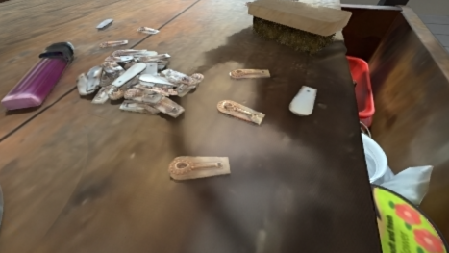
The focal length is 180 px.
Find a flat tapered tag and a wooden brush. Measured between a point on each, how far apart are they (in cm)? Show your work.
Flat tapered tag: pixel (305, 96), depth ≈ 10.7 cm
Wooden brush: pixel (284, 13), depth ≈ 13.9 cm
Gap across the image ≈ 7.0 cm
Depth gap = 13.9 − 10.7 = 3.2 cm
Distance = √(gap across the image² + depth gap²) = √(7.0² + 3.2²) = 7.7 cm
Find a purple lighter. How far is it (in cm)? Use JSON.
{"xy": [56, 56], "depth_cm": 15.0}
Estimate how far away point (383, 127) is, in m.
0.28
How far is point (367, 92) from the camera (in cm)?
32.8
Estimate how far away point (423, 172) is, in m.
0.18
